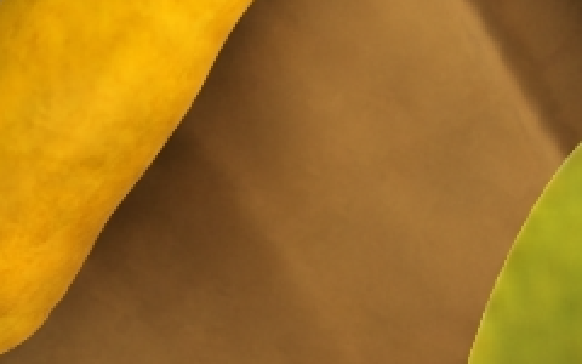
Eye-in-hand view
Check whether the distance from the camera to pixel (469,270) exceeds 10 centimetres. yes
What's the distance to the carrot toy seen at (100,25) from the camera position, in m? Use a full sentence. The carrot toy seen at (100,25) is at a depth of 0.21 metres.
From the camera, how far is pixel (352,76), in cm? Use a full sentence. In camera coordinates, pixel (352,76) has a depth of 24 centimetres.
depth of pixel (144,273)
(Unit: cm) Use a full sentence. The distance from the camera to pixel (144,273) is 25 centimetres.
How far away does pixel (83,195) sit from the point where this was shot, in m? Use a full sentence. From the viewpoint of this photo, pixel (83,195) is 0.21 metres away.
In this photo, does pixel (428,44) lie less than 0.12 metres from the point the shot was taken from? no
